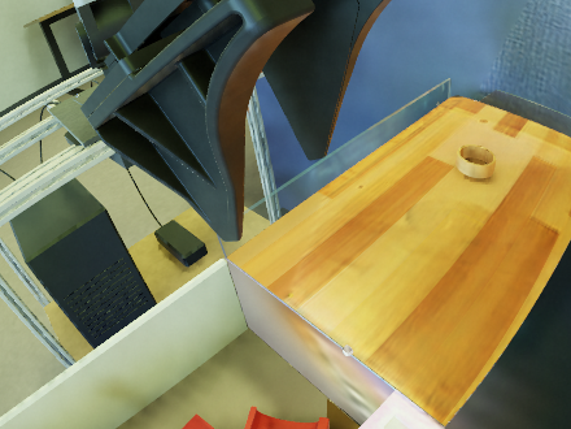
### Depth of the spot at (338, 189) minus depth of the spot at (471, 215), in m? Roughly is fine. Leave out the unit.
0.05

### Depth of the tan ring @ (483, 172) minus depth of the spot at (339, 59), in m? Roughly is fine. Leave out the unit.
0.16

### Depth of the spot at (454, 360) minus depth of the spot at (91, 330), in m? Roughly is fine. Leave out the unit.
-0.43

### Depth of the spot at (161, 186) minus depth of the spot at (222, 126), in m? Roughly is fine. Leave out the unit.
1.33

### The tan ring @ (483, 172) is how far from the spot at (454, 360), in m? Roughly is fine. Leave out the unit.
0.20

